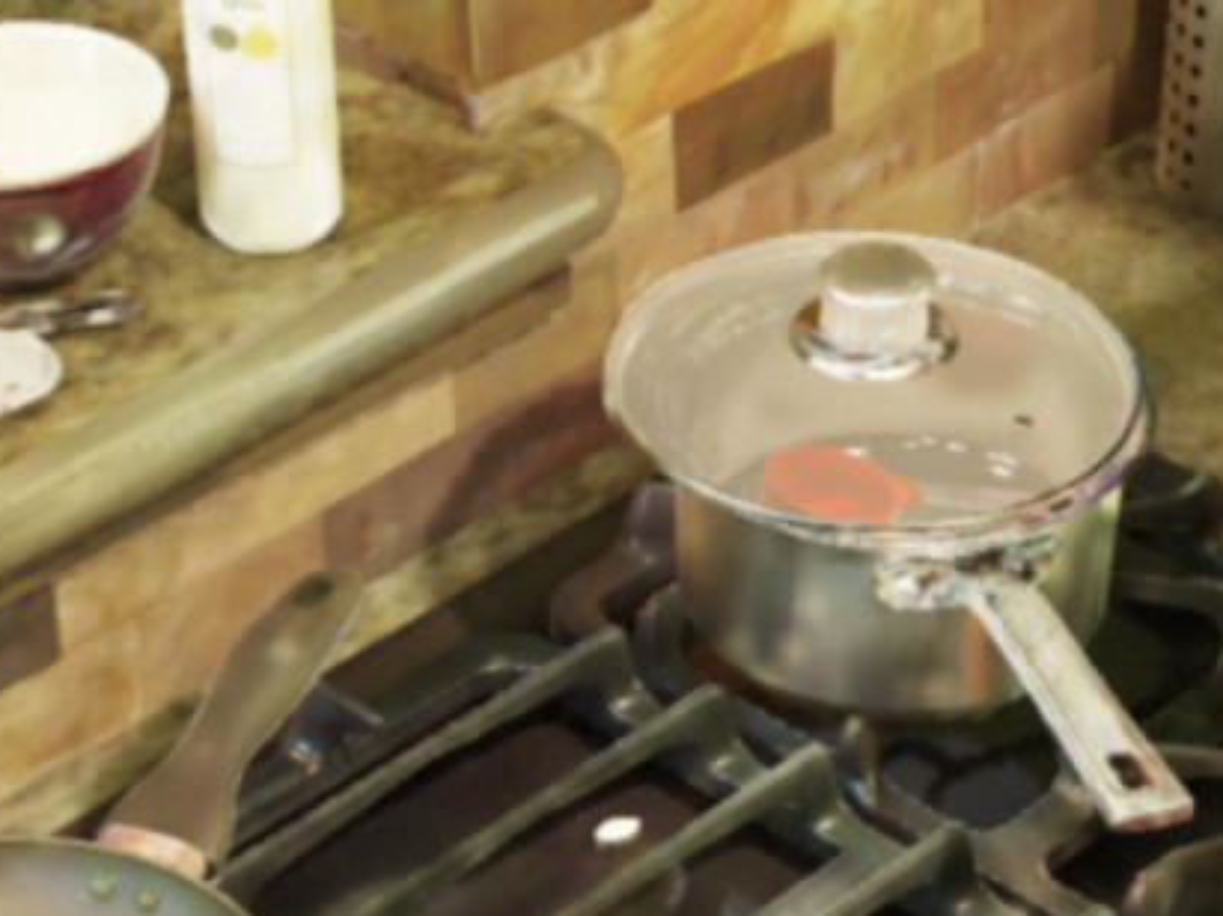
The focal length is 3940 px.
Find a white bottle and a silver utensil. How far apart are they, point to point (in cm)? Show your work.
White bottle: pixel (278, 126), depth ~ 140.8 cm
Silver utensil: pixel (22, 316), depth ~ 139.0 cm
Difference in the image plane ~ 11.2 cm
Depth difference = 140.8 - 139.0 = 1.8 cm
Straight-line distance = sqrt(difference in the image plane**2 + depth difference**2) = sqrt(11.2**2 + 1.8**2) = 11.3 cm
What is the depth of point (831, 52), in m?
1.66
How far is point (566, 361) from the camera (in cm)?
160.8
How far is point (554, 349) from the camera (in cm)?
159.8
